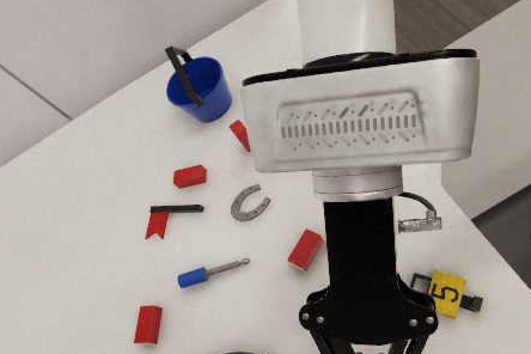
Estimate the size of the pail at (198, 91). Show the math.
Actual span: about 8.9 cm
Endpoints: (198, 57), (199, 121)
Span in the image = sqrt((199 - 198)^2 + (121 - 57)^2) = 64 px
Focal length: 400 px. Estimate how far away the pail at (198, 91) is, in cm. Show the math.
Depth = focal length * actual span / span in the image = 400 * 8.9 / 64 = 55.6 cm
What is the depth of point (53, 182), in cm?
60.9
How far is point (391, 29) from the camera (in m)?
0.228
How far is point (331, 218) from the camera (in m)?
0.253
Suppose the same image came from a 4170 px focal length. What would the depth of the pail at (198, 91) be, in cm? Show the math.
Depth = focal length * actual span / span in the image = 4170 * 8.9 / 64 = 579.9 cm
